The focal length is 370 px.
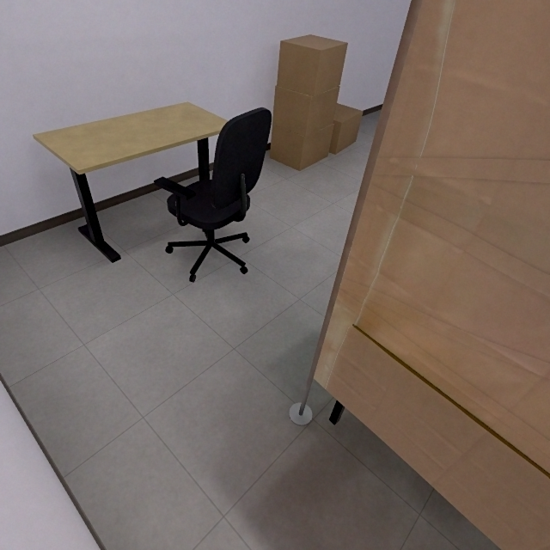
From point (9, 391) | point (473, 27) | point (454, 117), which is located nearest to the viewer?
point (473, 27)

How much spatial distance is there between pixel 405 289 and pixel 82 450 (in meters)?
1.579

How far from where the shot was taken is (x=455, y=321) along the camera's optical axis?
1044 mm

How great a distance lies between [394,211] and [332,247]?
75.76 inches

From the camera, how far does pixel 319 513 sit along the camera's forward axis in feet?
5.136

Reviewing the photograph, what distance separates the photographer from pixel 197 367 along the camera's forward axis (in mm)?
2037

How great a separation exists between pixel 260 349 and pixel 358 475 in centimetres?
82.6

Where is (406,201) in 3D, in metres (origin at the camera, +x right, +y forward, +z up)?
(0.360, 0.998, 0.200)

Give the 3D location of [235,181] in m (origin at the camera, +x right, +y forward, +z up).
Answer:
(-0.231, 2.159, 0.550)

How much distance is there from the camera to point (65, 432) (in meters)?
1.718

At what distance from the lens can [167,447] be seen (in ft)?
5.610

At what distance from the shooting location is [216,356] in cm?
210.3

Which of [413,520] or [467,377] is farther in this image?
[413,520]

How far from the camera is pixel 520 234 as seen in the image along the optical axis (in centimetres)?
82.3

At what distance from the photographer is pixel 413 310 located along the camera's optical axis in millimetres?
1144

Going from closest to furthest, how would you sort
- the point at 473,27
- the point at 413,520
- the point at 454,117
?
1. the point at 473,27
2. the point at 454,117
3. the point at 413,520

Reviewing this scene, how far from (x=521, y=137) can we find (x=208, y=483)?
1.680m

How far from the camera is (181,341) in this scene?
2.156 m

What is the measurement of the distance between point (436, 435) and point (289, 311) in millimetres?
1256

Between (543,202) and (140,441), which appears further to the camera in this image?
(140,441)

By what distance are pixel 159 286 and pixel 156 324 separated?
1.084ft

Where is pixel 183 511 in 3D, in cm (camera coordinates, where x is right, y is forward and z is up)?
(-38.1, 152.6, -98.7)

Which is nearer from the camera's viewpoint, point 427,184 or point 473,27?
point 473,27
